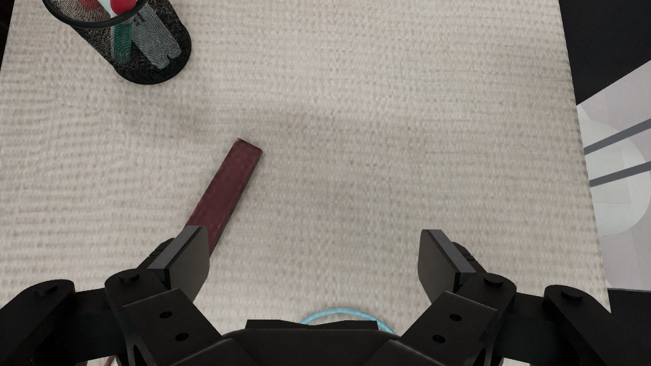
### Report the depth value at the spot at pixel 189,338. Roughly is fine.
~7 cm

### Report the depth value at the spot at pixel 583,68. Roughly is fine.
~62 cm

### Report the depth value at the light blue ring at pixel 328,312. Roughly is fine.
~33 cm

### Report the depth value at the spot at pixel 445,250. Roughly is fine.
~12 cm

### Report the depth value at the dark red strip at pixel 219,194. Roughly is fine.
~34 cm

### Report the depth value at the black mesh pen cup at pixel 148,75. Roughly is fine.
~38 cm

